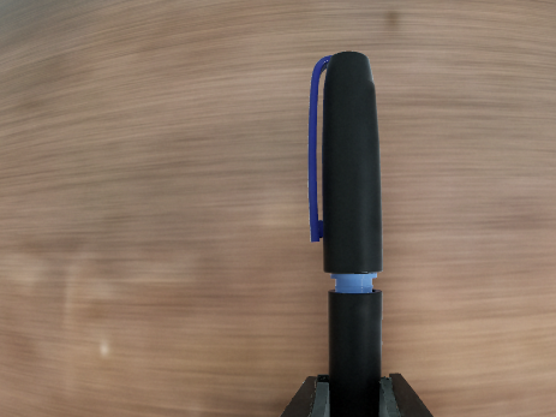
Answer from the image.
- What would it take, sideways and vertically, for the arm to point at the black pen cap at (354, 243)? Answer in cm.
- left by 0.1 cm and up by 3.6 cm
- How far forward of the tool tip is the black pen cap at (354, 243), along the tool axis? Answer in cm.
- 1.0 cm
